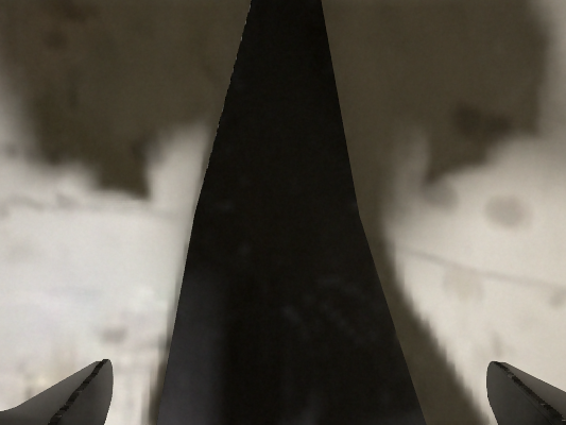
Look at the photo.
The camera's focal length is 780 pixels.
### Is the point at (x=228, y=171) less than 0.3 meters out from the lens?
Yes.

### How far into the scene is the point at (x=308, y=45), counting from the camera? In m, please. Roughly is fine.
0.15 meters.

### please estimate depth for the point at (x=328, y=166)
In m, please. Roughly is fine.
0.15 meters.

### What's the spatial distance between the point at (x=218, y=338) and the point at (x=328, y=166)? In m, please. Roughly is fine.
0.04 meters.

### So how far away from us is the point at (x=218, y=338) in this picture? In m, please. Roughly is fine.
0.14 meters.

